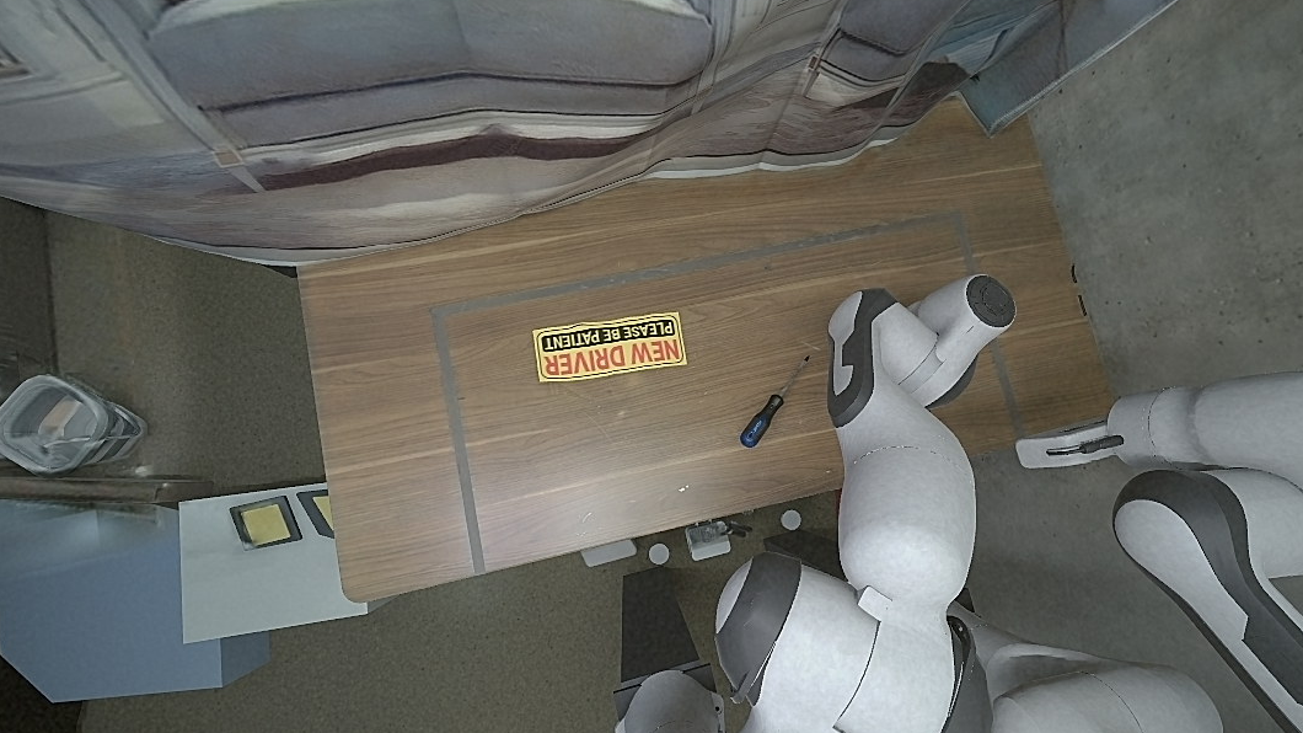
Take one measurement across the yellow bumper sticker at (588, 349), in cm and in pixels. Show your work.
True span: about 26.6 cm
Endpoints: (536, 357), (682, 336)
Span in pixels = sqrt((682 - 536)^2 + (357 - 336)^2) = 148 px
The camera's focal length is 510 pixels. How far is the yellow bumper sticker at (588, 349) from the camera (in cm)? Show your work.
Depth = focal length * true span / span in pixels = 510 * 26.6 / 148 = 91.7 cm
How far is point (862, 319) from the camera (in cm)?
59.8
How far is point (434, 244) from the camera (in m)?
0.918
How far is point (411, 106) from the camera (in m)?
0.641
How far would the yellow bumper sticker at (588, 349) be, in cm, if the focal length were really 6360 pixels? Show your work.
Depth = focal length * true span / span in pixels = 6360 * 26.6 / 148 = 1143.1 cm
